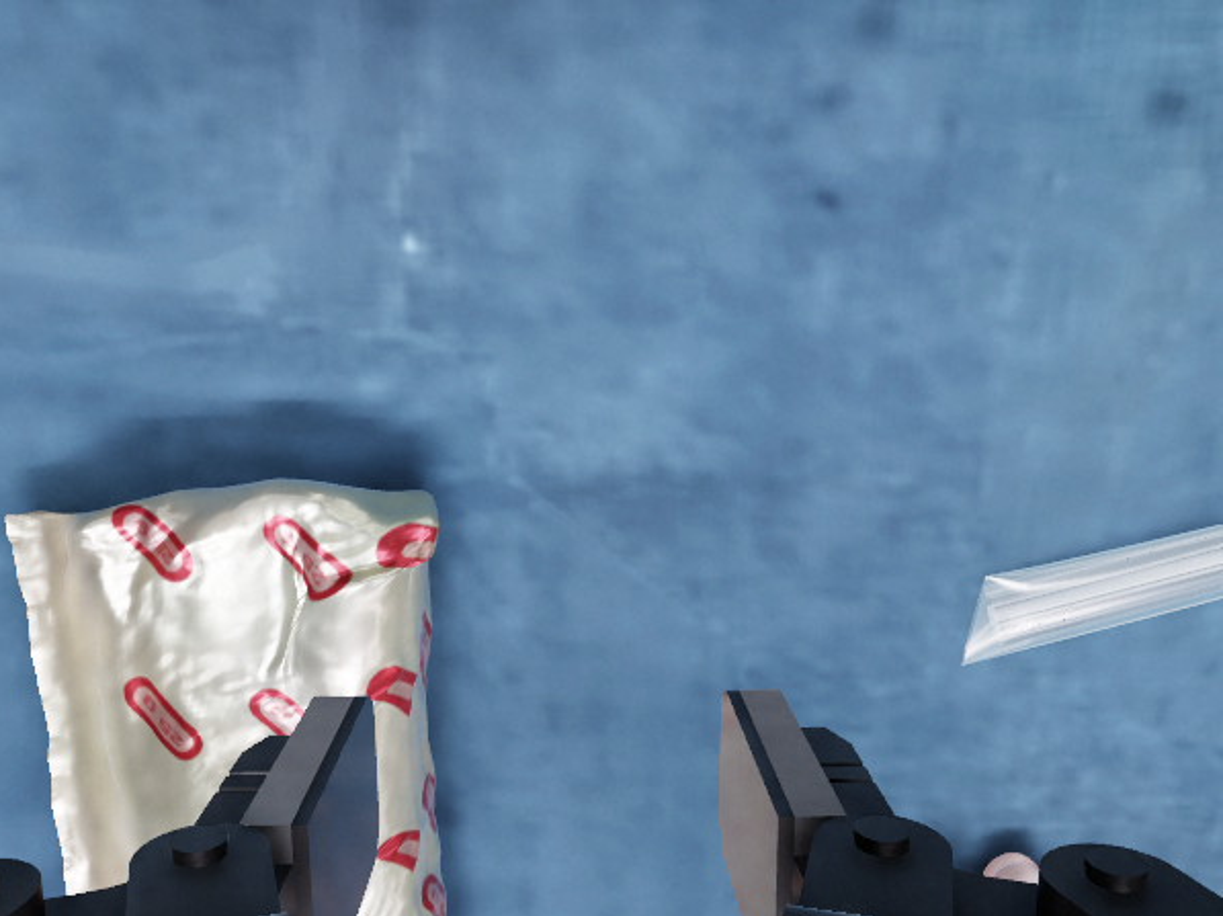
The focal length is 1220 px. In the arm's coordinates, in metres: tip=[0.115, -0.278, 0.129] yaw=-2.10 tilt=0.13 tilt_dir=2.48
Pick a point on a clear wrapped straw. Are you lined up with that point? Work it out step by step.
Clear wrapped straw: at (1162, 572)
Going straight down, the gripper lands at: (563, 459)
Error right in the image ≈ 0.131 m
Error up in the image ≈ -0.023 m
Image right, in the arm's axes = (cos(yaw), sin(yaw)) = (cos(-2.10), sin(-2.10)) = (-0.505, -0.863)
Image up, in the arm's axes = (-sin(yaw), cos(yaw)) = (0.863, -0.505)
Move = error right · image right + error up · image up = 0.131 · (-0.505, -0.863) + (-0.023) · (0.863, -0.505) = (-0.086, -0.101) m
Target = tip + move = (0.115, -0.278) + (-0.086, -0.101) = (0.029, -0.379) m
Length of the move = √((-0.086)² + (-0.101)²) = 0.133 m
Lined up (within 0.02 m)? 0.133 ≥ 0.02, so no
